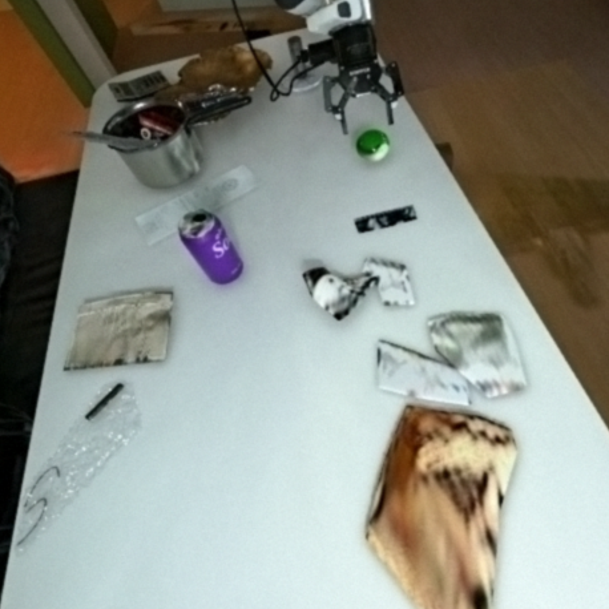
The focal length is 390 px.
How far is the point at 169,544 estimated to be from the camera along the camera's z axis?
489mm

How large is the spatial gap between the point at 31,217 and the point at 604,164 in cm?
216.9

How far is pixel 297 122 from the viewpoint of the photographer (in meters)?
0.890

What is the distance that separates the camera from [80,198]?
2.903 feet

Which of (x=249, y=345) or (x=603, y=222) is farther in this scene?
(x=603, y=222)

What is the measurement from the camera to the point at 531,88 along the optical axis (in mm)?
1931

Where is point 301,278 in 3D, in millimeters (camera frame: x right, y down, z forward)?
(-1, -43, 659)

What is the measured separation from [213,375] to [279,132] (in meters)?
0.574

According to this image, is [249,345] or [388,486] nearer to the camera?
[388,486]

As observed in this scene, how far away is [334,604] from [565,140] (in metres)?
2.057

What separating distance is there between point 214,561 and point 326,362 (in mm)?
278

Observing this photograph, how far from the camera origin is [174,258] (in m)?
0.739

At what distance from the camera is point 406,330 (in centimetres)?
57.0

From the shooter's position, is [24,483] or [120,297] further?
[120,297]

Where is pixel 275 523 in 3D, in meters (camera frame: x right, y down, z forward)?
(-0.031, 0.266, 0.474)

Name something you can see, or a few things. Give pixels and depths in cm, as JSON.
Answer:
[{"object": "clear plastic bag", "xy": [116, 430], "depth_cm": 57.3}, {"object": "green ball", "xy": [372, 149], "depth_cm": 73.8}, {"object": "orange-brown angular slab", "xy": [435, 509], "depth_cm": 42.8}, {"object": "purple soda can", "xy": [224, 269], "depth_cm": 64.7}, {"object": "white paper sheet", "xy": [224, 190], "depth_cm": 81.0}]

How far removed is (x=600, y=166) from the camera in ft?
5.173

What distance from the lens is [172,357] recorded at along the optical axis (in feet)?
2.065
